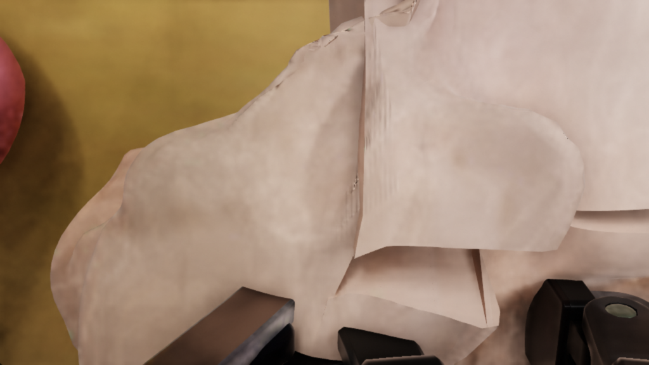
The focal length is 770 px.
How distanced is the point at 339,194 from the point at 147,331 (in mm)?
50

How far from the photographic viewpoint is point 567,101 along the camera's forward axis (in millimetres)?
134

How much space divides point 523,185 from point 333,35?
0.04 m

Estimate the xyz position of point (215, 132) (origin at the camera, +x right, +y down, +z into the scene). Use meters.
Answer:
(-0.018, -0.008, 0.129)

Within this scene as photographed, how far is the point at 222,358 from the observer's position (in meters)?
0.11

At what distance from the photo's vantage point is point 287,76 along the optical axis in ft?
0.40

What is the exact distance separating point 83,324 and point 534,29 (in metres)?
0.11

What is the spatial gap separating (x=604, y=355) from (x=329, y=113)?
0.06 meters

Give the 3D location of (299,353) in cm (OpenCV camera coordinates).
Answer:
(-0.4, 2.8, 12.6)

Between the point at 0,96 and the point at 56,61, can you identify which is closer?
the point at 0,96

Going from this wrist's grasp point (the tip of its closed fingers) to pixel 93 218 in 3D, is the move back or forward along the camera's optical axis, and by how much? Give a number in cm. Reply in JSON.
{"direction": "forward", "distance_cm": 2.4}

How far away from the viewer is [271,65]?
0.30 metres

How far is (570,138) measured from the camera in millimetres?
134

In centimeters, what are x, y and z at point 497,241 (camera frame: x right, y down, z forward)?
(2.5, 0.8, 10.9)

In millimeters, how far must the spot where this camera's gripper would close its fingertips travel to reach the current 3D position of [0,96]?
157

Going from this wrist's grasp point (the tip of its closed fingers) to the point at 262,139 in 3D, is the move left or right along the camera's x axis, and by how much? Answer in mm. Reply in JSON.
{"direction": "left", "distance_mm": 38}

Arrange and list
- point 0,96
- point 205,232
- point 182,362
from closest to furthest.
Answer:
point 182,362, point 205,232, point 0,96

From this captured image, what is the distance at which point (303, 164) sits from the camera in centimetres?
12.4

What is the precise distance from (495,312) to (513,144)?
0.03 meters

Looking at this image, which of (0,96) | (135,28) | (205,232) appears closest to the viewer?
(205,232)

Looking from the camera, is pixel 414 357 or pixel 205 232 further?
pixel 205 232

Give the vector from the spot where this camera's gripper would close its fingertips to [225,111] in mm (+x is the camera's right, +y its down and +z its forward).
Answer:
(-67, -47, 125)

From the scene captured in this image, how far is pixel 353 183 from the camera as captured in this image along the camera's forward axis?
12.3 cm

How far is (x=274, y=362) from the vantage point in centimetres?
11.9

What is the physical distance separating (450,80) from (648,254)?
0.153 feet

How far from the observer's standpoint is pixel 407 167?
0.370 feet

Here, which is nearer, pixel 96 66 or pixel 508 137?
pixel 508 137
